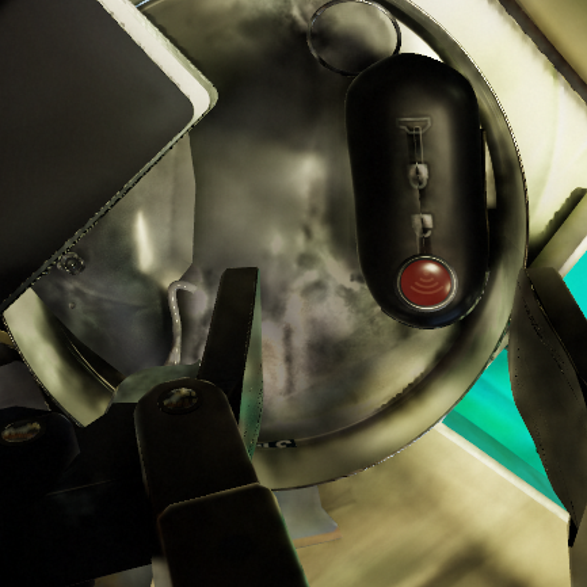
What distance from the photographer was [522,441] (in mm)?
229

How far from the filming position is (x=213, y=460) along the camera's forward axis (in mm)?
96

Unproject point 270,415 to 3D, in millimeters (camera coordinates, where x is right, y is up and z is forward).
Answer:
(-6, -33, 231)

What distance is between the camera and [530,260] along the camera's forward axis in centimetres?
21.7

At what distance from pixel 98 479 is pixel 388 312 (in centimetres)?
11.3

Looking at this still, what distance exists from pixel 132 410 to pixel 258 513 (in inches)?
1.44

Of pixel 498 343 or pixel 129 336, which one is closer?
pixel 498 343

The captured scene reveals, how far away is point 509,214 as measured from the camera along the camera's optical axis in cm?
20.8

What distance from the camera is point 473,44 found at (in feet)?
0.665

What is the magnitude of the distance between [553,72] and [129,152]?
11.1 cm

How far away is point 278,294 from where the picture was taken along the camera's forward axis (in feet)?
0.726

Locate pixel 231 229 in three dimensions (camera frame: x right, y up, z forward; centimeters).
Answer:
(-1.6, 1.7, 21.7)

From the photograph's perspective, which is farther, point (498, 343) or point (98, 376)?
point (98, 376)

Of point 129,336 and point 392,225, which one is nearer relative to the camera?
point 392,225

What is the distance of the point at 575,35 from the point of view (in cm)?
17.5

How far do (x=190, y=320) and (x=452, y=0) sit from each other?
0.351ft

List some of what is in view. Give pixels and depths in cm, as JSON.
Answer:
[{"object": "car key fob", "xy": [410, 223], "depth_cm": 19.3}]

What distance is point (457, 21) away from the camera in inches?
7.93
